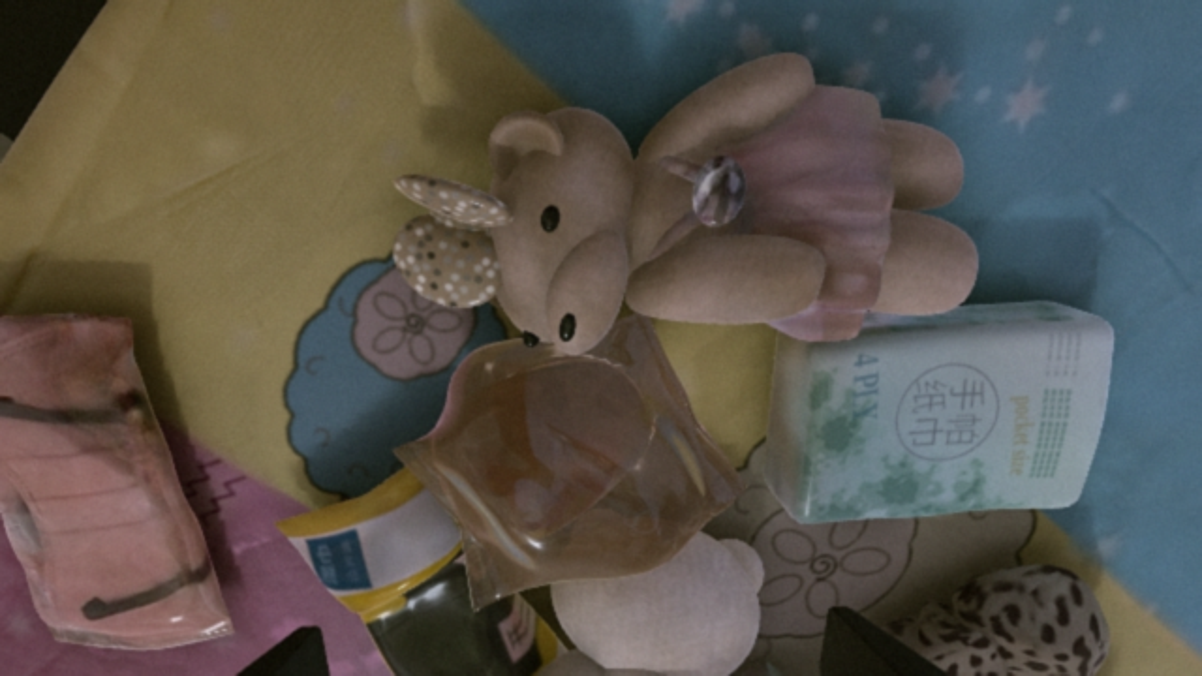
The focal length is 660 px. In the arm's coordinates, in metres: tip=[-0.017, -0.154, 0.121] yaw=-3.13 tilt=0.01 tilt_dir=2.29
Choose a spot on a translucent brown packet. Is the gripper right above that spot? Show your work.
Translucent brown packet: at (551, 487)
Spot straight below the gripper: (576, 534)
Error right in the picture ≈ -0.005 m
Error up in the picture ≈ 0.009 m
Picture right, in the arm's axes = (cos(yaw), sin(yaw)) = (cos(-3.13), sin(-3.13)) = (-1.000, -0.012)
Picture up, in the arm's axes = (-sin(yaw), cos(yaw)) = (0.012, -1.000)
Move = error right × picture right + error up × picture up = -0.005 × (-1.000, -0.012) + 0.009 × (0.012, -1.000) = (0.005, -0.009) m
Target = tip + move = (-0.017, -0.154) + (0.005, -0.009) = (-0.012, -0.163) m
Distance to move = √(0.005² + (-0.009)²) = 0.010 m
Lined up (within 0.02 m)? 0.010 < 0.02, so yes
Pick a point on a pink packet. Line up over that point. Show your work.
Pink packet: at (102, 577)
Spot straight below the gripper: (576, 534)
Error right in the picture ≈ -0.127 m
Error up in the picture ≈ -0.042 m
Picture right, in the arm's axes = (cos(yaw), sin(yaw)) = (cos(-3.13), sin(-3.13)) = (-1.000, -0.012)
Picture up, in the arm's axes = (-sin(yaw), cos(yaw)) = (0.012, -1.000)
Move = error right × picture right + error up × picture up = -0.127 × (-1.000, -0.012) + (-0.042) × (0.012, -1.000) = (0.126, 0.044) m
Target = tip + move = (-0.017, -0.154) + (0.126, 0.044) = (0.109, -0.110) m
Distance to move = √(0.126² + 0.044²) = 0.133 m
Already lined up (within 0.02 m)? 0.133 ≥ 0.02, so no
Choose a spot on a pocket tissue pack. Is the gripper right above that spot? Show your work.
Pocket tissue pack: at (951, 404)
Spot straight below the gripper: (576, 534)
Error right in the picture ≈ 0.093 m
Error up in the picture ≈ 0.009 m
Picture right, in the arm's axes = (cos(yaw), sin(yaw)) = (cos(-3.13), sin(-3.13)) = (-1.000, -0.012)
Picture up, in the arm's axes = (-sin(yaw), cos(yaw)) = (0.012, -1.000)
Move = error right × picture right + error up × picture up = 0.093 × (-1.000, -0.012) + 0.009 × (0.012, -1.000) = (-0.093, -0.010) m
Target = tip + move = (-0.017, -0.154) + (-0.093, -0.010) = (-0.110, -0.164) m
Distance to move = √((-0.093)² + (-0.010)²) = 0.094 m
Lined up (within 0.02 m)? 0.094 ≥ 0.02, so no
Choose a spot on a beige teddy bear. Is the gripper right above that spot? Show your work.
Beige teddy bear: at (755, 156)
Spot straight below the gripper: (576, 534)
Error right in the picture ≈ 0.040 m
Error up in the picture ≈ 0.068 m
Picture right, in the arm's axes = (cos(yaw), sin(yaw)) = (cos(-3.13), sin(-3.13)) = (-1.000, -0.012)
Picture up, in the arm's axes = (-sin(yaw), cos(yaw)) = (0.012, -1.000)
Move = error right × picture right + error up × picture up = 0.040 × (-1.000, -0.012) + 0.068 × (0.012, -1.000) = (-0.039, -0.068) m
Target = tip + move = (-0.017, -0.154) + (-0.039, -0.068) = (-0.056, -0.222) m
Distance to move = √((-0.039)² + (-0.068)²) = 0.078 m
Lined up (within 0.02 m)? 0.078 ≥ 0.02, so no
